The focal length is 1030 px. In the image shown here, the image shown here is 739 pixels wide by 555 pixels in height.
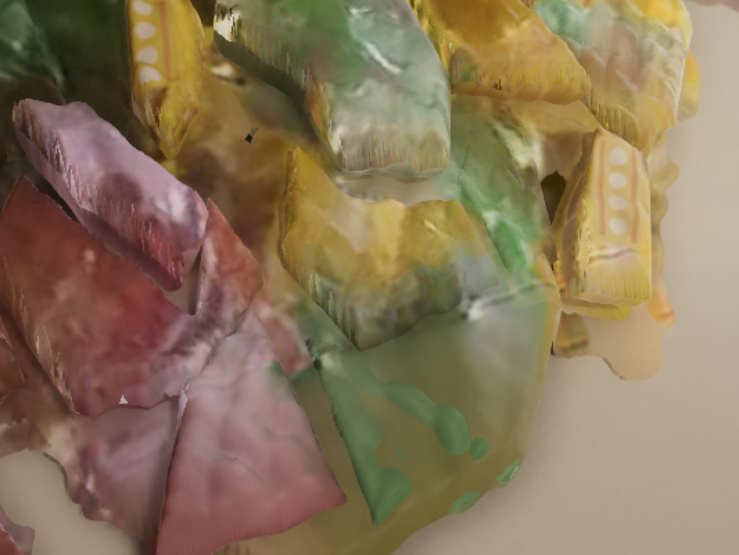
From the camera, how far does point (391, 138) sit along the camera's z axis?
16.0 cm

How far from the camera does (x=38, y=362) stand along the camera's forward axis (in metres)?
0.149

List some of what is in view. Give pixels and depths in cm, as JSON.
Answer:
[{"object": "red wrapped sweet", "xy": [108, 333], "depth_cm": 14.6}, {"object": "green wrapped sweet", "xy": [416, 408], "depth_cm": 15.2}, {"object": "yellow wrapped sweet", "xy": [601, 188], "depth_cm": 17.7}]

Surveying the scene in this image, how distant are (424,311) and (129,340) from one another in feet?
0.145

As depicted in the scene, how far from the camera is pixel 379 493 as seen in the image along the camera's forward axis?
0.146 m

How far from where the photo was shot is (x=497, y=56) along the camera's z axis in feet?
0.573

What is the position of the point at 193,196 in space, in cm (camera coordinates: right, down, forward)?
(-2.6, -1.2, 15.1)

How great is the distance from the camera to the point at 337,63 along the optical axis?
0.163 metres

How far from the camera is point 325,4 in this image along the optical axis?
0.547 feet

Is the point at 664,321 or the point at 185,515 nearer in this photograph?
the point at 185,515

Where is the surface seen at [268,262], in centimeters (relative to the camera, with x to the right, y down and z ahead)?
(-1.6, -0.2, 15.8)

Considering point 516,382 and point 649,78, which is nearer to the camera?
point 516,382

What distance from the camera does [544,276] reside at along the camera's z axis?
0.549 feet

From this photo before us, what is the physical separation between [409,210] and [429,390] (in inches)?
1.14

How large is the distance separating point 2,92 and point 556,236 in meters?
0.096

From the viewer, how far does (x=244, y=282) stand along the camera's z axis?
0.504 ft

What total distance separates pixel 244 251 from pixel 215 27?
0.038m

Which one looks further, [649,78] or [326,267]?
[649,78]
